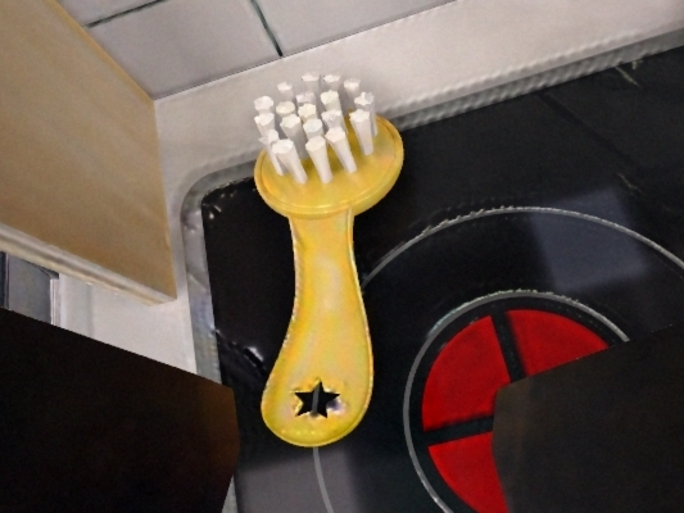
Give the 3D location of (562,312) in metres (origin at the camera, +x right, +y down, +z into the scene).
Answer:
(0.056, 0.014, 0.140)

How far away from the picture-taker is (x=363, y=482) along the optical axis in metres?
0.14

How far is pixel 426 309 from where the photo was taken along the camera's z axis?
0.15m

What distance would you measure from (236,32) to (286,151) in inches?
2.41

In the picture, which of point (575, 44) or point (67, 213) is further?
point (575, 44)

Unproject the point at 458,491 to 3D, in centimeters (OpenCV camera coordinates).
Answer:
(2.8, 5.6, 13.3)

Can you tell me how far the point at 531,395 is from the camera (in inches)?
2.56

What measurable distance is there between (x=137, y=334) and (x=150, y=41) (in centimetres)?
8.8

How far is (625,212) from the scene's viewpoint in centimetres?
14.4

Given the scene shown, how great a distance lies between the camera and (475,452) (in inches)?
5.32

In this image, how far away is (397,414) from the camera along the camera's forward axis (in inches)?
5.61

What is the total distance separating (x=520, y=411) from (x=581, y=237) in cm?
8.8

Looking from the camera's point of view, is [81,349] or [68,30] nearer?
[81,349]

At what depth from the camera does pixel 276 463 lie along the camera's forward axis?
0.15 meters

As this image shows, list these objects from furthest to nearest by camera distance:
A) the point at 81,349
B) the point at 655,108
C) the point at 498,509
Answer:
1. the point at 655,108
2. the point at 498,509
3. the point at 81,349

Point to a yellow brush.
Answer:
(329, 321)

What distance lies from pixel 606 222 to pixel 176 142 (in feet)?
0.44

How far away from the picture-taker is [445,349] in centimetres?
14.4
